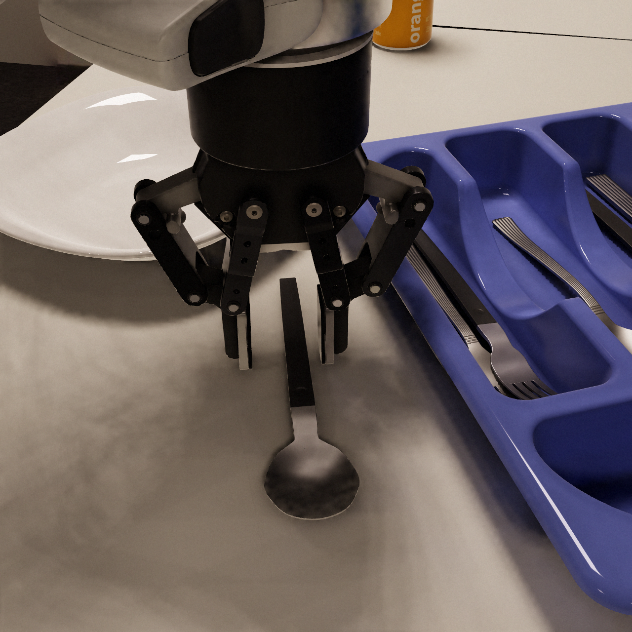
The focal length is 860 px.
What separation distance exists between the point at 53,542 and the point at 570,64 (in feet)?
1.976

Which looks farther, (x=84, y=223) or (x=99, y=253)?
(x=84, y=223)

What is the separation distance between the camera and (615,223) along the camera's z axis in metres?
0.527

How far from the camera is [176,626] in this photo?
12.87 inches

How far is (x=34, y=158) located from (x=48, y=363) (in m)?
0.194

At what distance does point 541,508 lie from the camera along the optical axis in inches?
12.36

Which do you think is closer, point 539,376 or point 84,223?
point 539,376

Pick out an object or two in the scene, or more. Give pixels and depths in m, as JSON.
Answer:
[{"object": "black handled spoon", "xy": [316, 474], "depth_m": 0.384}, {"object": "ribbed knife", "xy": [600, 183], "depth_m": 0.574}, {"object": "black handled fork", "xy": [516, 374], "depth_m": 0.425}]

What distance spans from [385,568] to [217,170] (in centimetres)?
17.7

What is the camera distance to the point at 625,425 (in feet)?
1.190

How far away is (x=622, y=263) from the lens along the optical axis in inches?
19.63

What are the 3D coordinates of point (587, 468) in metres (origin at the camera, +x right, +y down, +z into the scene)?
(0.116, 0.066, 0.369)

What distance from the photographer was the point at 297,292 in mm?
488

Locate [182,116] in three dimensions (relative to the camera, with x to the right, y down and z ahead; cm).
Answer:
(-9.7, -14.5, 62.5)

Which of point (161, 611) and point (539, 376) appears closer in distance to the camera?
point (161, 611)

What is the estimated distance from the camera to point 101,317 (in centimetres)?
48.0

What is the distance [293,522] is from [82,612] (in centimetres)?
9.1

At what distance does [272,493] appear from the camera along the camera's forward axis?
36.8 cm
